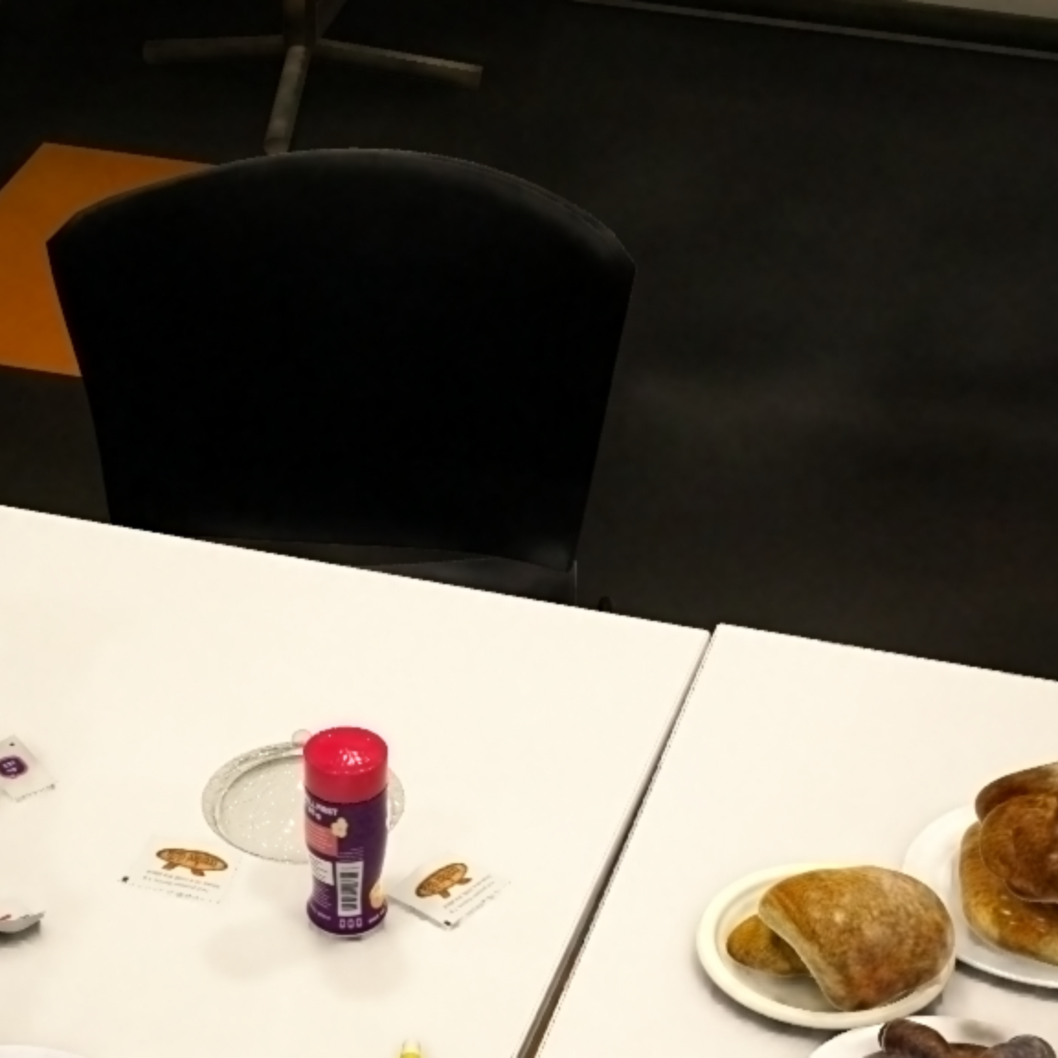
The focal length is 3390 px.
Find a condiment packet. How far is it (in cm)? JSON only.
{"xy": [188, 858], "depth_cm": 205.5}
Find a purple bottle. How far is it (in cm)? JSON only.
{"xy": [360, 853], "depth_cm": 196.2}
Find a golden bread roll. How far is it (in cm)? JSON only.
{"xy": [849, 917], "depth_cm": 190.9}
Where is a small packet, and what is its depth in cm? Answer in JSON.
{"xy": [13, 777], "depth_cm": 212.5}
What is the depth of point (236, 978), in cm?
196.4
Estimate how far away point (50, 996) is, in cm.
194.7
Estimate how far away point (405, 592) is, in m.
2.324
